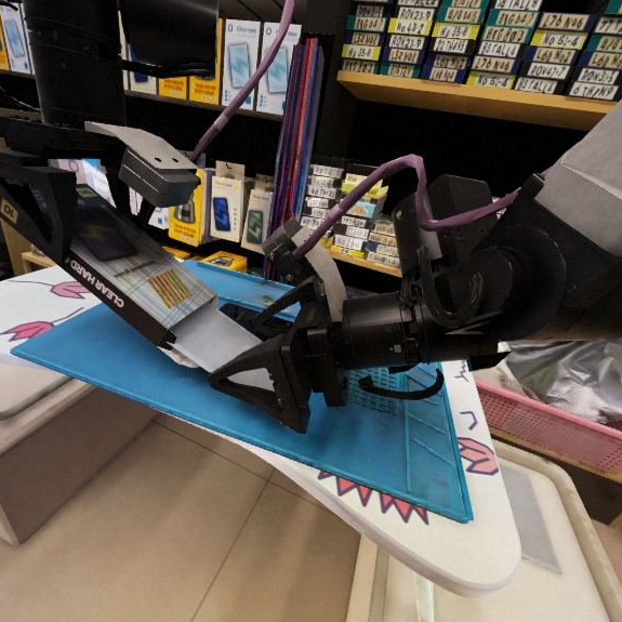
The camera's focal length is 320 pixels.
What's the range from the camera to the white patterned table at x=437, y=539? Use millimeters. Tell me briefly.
221mm.

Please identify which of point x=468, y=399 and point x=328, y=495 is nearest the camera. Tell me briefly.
Point x=328, y=495, it seems.

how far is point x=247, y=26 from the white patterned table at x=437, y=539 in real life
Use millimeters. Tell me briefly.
It comes to 1015mm.

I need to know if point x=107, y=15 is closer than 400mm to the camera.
Yep.

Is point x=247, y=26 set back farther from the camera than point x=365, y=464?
Yep.

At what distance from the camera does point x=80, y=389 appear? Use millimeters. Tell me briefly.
535mm.

